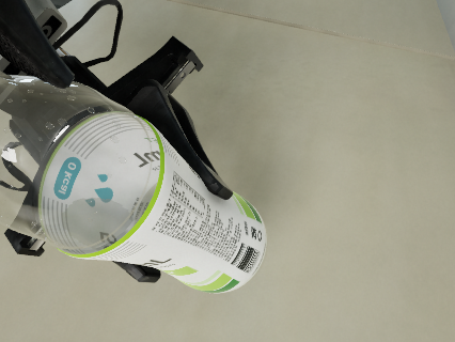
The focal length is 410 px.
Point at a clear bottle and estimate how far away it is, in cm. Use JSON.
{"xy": [35, 154], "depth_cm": 13.4}
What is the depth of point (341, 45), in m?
0.729
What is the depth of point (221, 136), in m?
0.509
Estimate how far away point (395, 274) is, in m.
0.377
